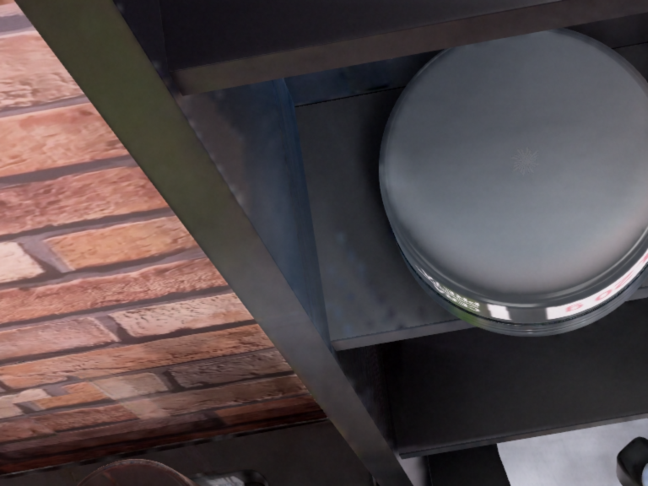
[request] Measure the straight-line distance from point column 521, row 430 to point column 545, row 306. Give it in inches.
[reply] 12.3 inches.
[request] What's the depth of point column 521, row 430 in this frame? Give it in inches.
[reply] 35.5 inches.
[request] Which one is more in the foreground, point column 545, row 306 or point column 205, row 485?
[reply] Point column 545, row 306.
